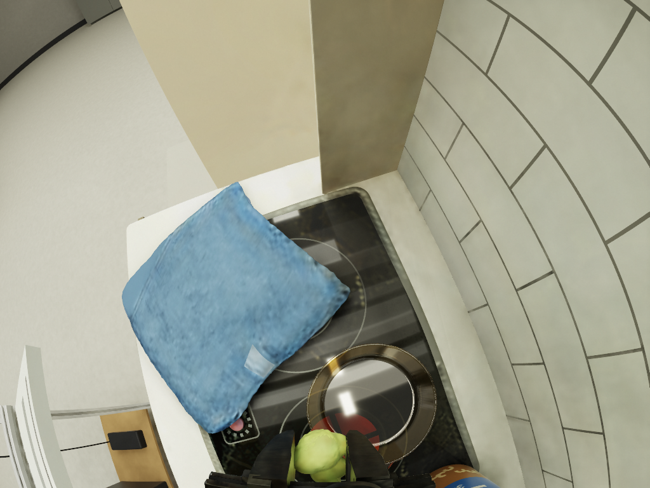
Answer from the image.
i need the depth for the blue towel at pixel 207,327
200 mm.
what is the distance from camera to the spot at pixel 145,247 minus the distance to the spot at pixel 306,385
49 mm.
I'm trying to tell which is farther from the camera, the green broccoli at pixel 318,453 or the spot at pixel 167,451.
The spot at pixel 167,451.
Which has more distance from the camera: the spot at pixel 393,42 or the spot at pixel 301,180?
The spot at pixel 301,180.
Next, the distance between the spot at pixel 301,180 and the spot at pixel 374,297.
126 mm.
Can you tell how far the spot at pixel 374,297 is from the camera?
218 mm.
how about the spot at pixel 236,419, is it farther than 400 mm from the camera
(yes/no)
No.
